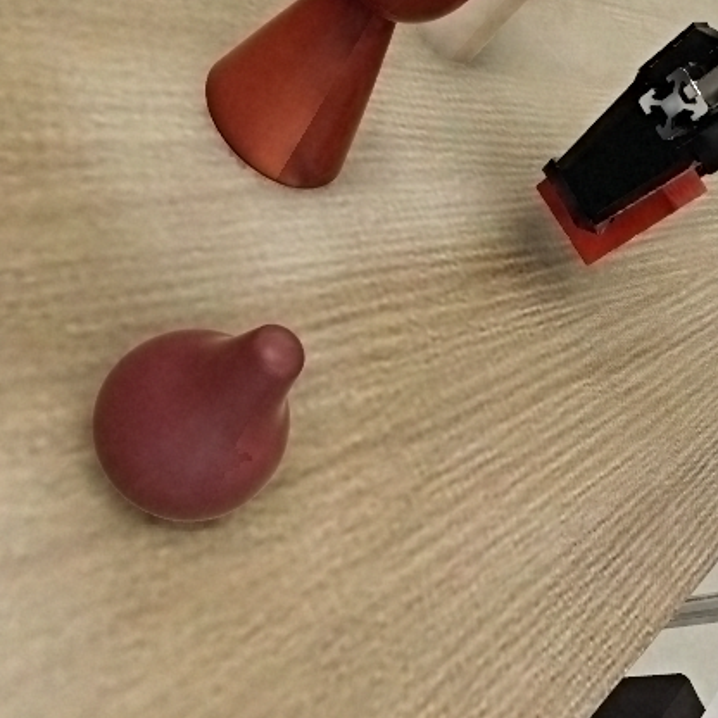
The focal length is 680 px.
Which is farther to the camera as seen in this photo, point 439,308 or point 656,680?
point 656,680

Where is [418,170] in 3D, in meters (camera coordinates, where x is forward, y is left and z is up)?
(0.204, -0.017, 0.055)

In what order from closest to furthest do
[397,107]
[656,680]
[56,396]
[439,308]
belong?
[56,396], [439,308], [397,107], [656,680]

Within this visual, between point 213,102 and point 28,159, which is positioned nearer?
point 28,159

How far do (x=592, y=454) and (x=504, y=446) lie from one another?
37 millimetres

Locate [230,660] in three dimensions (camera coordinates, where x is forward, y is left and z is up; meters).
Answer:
(0.112, 0.022, -0.051)

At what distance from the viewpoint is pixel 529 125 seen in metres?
0.258

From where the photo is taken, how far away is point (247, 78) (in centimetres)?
15.5

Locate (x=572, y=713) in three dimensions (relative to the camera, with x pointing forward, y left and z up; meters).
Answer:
(0.151, -0.048, -0.081)

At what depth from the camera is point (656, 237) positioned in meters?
0.285

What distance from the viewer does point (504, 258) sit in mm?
212

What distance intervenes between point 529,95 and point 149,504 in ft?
0.739

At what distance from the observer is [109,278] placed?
5.08 inches

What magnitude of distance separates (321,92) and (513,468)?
100 mm

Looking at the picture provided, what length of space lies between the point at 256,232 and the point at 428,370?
2.11 inches

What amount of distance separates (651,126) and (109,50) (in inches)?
5.16

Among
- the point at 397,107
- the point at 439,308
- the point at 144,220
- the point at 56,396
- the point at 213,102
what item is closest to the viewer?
the point at 56,396

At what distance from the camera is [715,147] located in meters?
0.162

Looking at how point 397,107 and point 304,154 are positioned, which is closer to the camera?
point 304,154

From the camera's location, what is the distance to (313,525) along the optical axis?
132 millimetres

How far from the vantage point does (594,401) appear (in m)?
0.209

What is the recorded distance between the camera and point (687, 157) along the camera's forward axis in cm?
16.5

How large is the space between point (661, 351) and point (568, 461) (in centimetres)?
8.3
